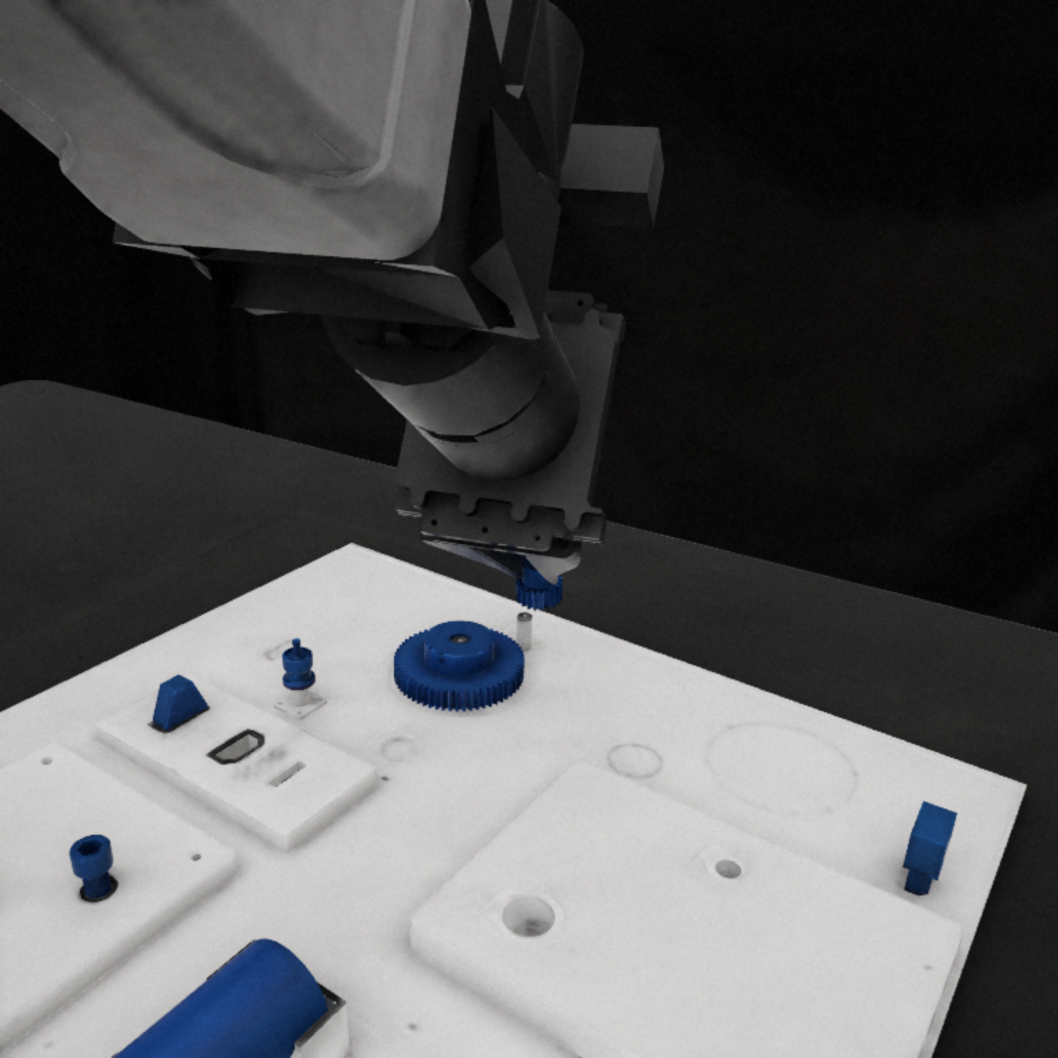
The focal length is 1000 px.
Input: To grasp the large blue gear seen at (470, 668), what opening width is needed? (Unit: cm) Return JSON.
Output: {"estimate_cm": 6.1}
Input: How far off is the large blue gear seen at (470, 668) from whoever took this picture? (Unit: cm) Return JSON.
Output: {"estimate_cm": 46.1}
